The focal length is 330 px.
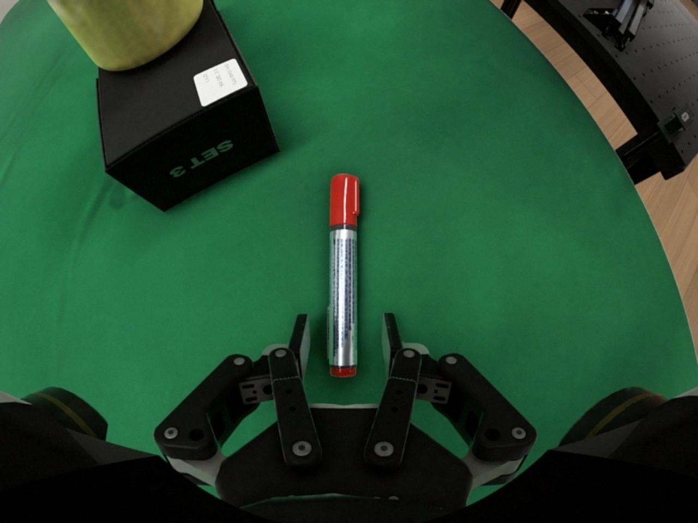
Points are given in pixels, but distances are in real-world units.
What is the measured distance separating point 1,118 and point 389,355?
21.62 inches

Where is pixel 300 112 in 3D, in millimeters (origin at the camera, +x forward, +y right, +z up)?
(238, -38, 115)

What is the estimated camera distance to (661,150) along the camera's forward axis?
0.763 feet

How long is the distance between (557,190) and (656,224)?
1406mm

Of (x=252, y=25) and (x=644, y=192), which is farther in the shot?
(x=644, y=192)

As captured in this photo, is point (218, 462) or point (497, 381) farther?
point (497, 381)

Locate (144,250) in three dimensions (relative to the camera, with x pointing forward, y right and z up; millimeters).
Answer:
(217, -152, 8)

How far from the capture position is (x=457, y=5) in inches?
10.57

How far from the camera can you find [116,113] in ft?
0.503

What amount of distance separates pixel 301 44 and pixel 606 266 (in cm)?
32.4

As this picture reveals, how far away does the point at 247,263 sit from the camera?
0.216m

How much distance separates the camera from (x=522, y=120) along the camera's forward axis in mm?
242

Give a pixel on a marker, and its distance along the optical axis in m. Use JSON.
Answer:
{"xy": [341, 352], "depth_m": 0.191}

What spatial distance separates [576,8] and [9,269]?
65.8cm

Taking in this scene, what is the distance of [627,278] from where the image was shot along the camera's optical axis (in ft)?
0.722

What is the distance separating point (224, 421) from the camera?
4.80 inches

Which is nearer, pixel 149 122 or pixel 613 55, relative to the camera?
pixel 149 122

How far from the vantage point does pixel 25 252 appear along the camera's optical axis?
0.699 ft
